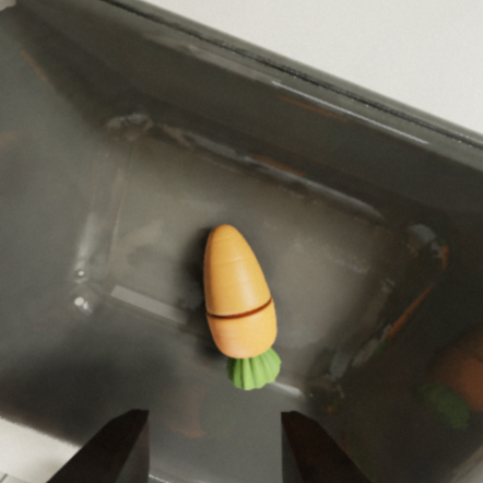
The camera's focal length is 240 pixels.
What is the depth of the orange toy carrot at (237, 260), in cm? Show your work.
Actual size ≈ 4.5 cm
Opposite edges: (237, 229), (237, 316)
Apparent size = 316 − 229 = 87 px
Distance = focal length × actual size ÷ apparent size = 240 × 4.5 ÷ 87 = 12.4 cm
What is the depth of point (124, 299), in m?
0.164
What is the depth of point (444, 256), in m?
0.123
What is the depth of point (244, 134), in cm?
11.4
